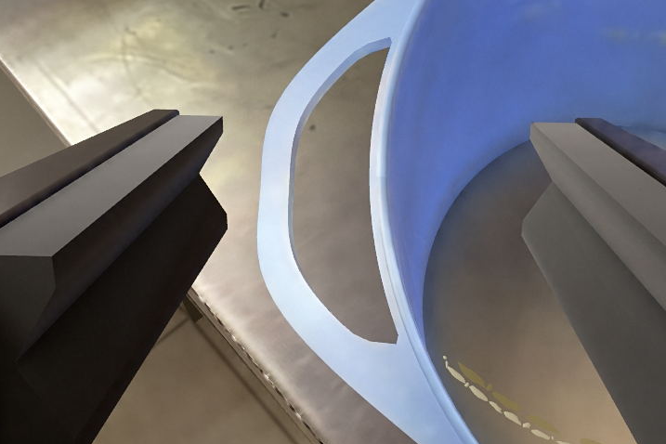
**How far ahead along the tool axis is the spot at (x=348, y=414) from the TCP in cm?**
About 19.8cm.

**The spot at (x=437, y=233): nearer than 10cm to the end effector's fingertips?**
No.

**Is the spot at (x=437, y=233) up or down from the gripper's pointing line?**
Down.

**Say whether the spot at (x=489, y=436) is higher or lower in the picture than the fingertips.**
Lower.

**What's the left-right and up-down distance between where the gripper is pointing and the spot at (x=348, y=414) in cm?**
1.5cm to the left and 17.6cm down.

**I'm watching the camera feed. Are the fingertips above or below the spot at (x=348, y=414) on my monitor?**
Above.

